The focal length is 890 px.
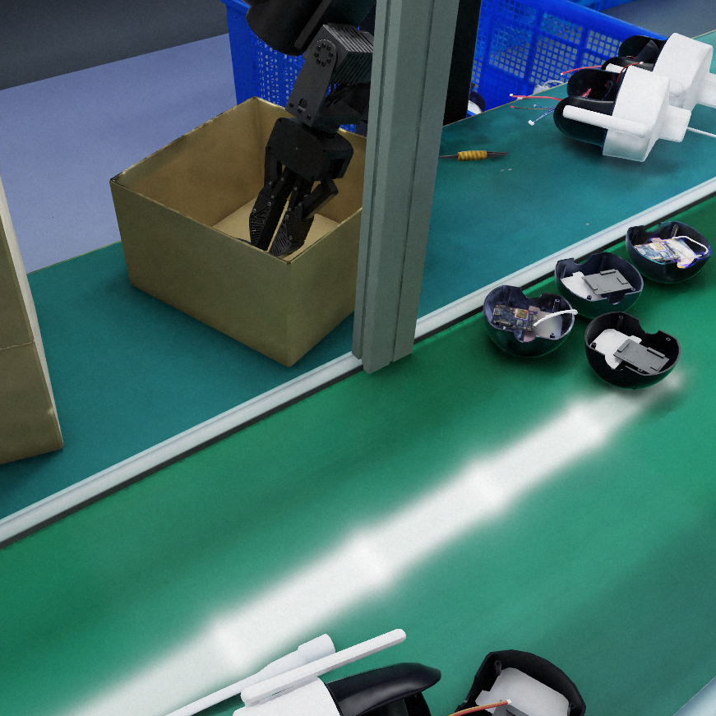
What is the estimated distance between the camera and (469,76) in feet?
5.03

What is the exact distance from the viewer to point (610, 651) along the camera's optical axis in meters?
0.81

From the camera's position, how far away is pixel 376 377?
106.1 cm

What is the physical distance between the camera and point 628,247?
3.975 feet

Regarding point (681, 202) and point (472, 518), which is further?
point (681, 202)

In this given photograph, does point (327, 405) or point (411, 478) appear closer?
point (411, 478)

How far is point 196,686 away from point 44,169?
236.5 centimetres

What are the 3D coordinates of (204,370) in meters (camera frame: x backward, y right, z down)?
(-1.050, -0.181, 0.014)

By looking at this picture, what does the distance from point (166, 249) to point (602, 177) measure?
2.365 feet

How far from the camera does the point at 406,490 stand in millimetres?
939

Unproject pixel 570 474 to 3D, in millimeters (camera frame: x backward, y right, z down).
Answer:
(-964, 231, 126)

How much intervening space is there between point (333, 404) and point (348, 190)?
0.35 metres

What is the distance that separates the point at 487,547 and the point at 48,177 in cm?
229.8

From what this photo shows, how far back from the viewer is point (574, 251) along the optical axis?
124.9 centimetres

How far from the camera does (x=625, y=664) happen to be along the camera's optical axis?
2.641ft

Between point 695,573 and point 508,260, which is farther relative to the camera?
point 508,260

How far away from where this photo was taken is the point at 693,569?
88.2 cm

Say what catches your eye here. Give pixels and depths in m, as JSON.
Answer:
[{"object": "black rounded housing", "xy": [653, 361], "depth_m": 1.054}, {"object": "blue plastic crate", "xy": [496, 89], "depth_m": 2.549}]
